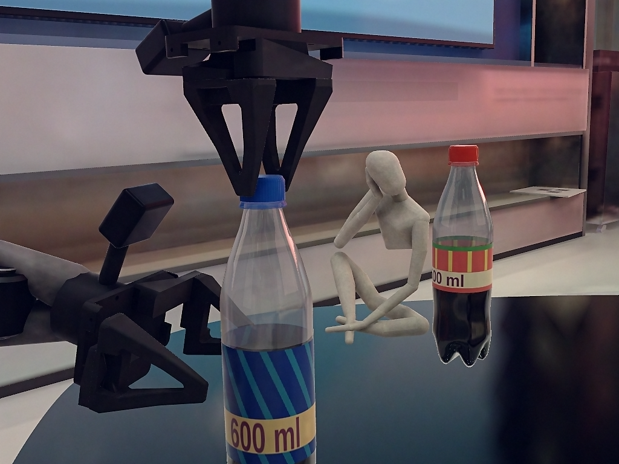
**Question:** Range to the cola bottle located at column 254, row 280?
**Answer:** 429mm.

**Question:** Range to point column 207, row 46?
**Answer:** 427mm.

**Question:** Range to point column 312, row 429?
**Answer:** 460mm.

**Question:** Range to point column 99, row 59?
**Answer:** 1677mm.

